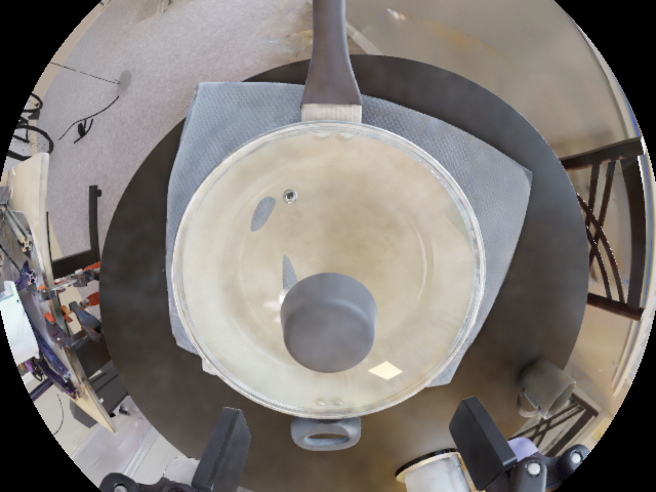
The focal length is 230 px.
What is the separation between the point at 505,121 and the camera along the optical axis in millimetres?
211

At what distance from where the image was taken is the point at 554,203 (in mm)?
231

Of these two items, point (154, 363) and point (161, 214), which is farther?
point (154, 363)

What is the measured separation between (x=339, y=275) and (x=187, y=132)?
229mm

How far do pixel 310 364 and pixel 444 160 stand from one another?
0.231m

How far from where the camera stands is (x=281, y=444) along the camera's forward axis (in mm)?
306

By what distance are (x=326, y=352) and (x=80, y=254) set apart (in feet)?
5.220

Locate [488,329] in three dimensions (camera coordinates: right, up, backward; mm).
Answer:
(235, -122, -264)

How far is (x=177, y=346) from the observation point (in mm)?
265

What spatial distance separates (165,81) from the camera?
819 mm

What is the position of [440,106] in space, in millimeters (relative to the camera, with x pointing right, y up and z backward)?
(130, 163, -211)

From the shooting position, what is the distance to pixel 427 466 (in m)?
0.304

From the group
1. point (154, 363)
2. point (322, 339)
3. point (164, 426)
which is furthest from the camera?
point (164, 426)

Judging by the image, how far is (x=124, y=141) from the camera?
0.874 metres

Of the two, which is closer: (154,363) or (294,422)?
(294,422)

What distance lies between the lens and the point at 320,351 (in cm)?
11.9

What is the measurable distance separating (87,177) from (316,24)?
1.832m
